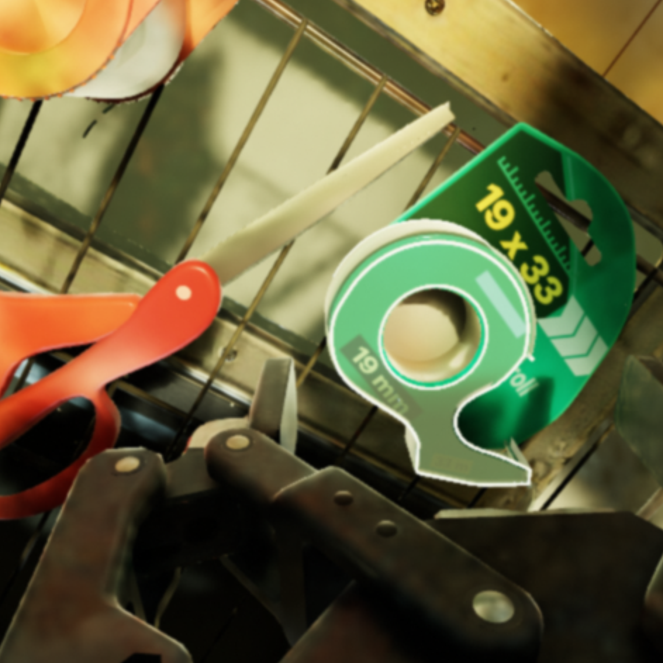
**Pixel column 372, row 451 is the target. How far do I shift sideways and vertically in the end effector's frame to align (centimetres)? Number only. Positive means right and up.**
(-1.5, -9.2)

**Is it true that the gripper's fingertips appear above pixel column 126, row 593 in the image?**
Yes

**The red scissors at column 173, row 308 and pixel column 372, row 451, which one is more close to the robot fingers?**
red scissors at column 173, row 308

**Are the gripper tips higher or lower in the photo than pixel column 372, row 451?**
Higher

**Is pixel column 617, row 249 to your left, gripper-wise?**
No

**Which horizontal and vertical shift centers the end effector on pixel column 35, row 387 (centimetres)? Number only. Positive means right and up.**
(-12.7, -1.6)

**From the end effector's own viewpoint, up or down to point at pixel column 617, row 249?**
up

